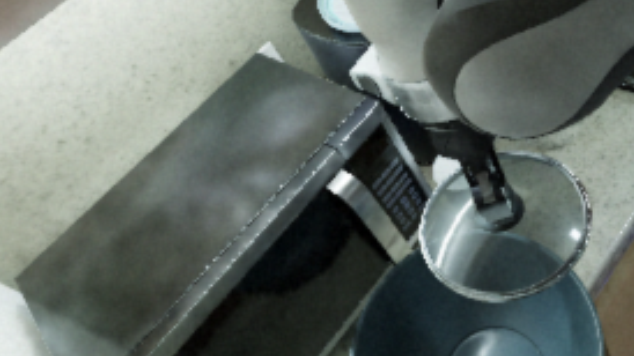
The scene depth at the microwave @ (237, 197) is 29 in.
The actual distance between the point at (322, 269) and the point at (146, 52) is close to 17 in.
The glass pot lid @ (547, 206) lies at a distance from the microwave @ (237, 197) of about 15 in.
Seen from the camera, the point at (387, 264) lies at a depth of 33 in.
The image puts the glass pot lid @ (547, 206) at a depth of 22 in.
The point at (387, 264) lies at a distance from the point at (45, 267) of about 19 in.
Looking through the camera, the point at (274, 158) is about 29 in away.
